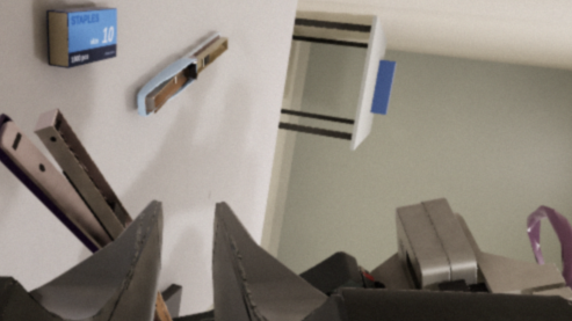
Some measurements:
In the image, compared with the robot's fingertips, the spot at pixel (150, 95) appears higher.
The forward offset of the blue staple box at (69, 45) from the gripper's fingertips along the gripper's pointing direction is 0.14 m.
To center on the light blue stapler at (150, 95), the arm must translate left.
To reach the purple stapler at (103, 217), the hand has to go left.
